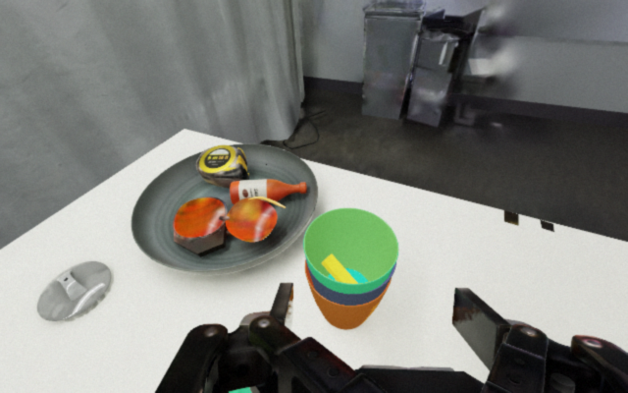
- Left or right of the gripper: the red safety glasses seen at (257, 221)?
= left
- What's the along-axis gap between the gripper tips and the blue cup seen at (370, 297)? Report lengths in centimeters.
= 5.8
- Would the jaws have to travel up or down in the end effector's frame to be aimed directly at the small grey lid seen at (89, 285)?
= down
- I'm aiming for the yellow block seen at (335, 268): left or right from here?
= left
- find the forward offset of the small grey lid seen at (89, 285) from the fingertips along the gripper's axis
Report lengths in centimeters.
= 14.9
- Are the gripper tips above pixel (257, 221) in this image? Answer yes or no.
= No.
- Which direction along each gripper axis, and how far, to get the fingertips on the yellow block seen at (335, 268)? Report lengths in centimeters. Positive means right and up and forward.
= -1.4, -2.8, 10.4
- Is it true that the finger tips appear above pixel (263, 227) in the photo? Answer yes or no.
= No.
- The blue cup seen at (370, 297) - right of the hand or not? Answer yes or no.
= Yes.
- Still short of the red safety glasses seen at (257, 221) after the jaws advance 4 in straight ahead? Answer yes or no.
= Yes.
